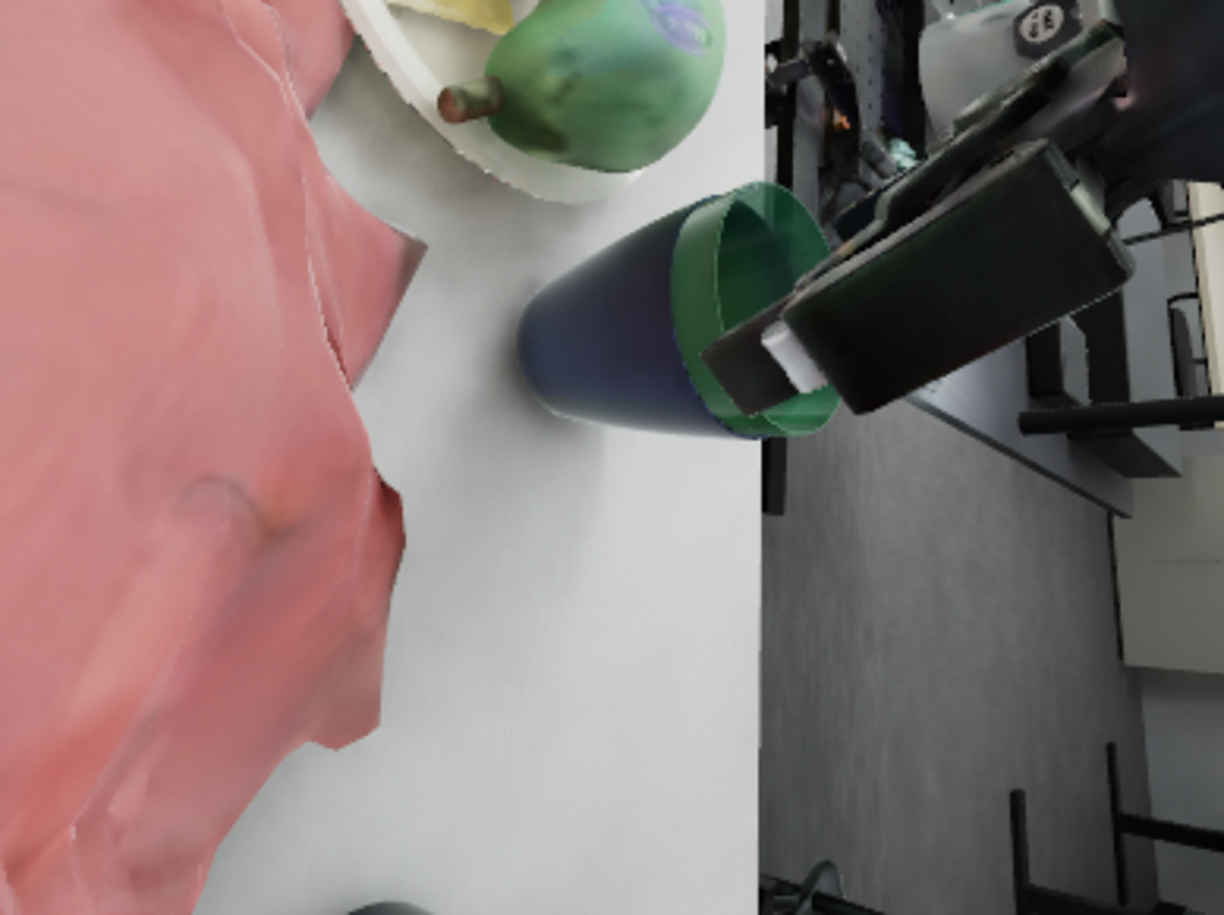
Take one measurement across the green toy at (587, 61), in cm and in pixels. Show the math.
Real size ~ 6.3 cm
Edge pixels: (535, 6), (671, 150)
Apparent size = sqrt((671 - 535)**2 + (150 - 6)**2) = 198 px
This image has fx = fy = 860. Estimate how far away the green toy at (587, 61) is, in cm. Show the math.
Distance = focal length * real size / apparent size = 860 * 6.3 / 198 = 27.4 cm
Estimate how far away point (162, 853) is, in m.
0.176
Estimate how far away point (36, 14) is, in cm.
12.7
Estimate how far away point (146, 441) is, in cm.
13.6
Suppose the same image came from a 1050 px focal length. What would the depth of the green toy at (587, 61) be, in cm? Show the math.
Distance = focal length * real size / apparent size = 1050 * 6.3 / 198 = 33.4 cm
